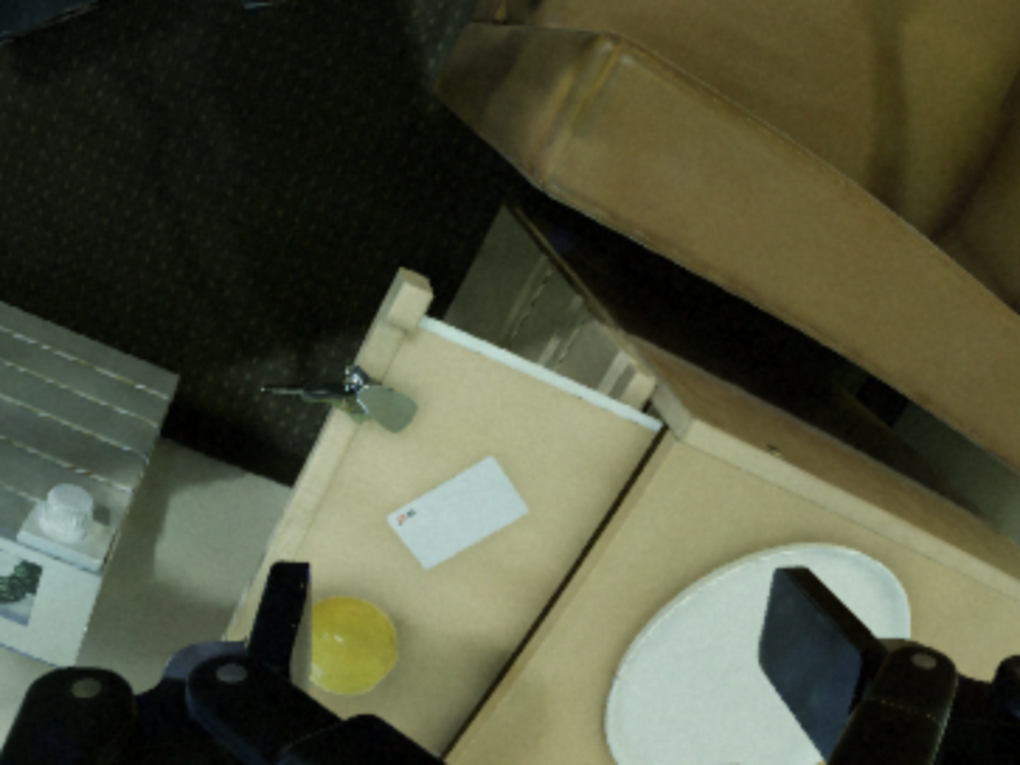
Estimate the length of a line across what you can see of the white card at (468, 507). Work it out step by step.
Actual span ≈ 8.6 cm
Endpoints: (405, 544), (511, 482)
Span in pixels = sqrt((511 - 405)^2 + (544 - 482)^2) = 123 px
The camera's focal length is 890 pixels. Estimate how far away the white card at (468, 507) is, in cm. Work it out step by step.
Depth = focal length * actual span / span in pixels = 890 * 8.6 / 123 = 62.2 cm
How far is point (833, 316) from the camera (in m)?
0.565
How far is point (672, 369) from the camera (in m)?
0.652
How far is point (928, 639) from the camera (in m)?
0.654
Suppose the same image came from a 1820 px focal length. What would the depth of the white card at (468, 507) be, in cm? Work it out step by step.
Depth = focal length * actual span / span in pixels = 1820 * 8.6 / 123 = 127.3 cm
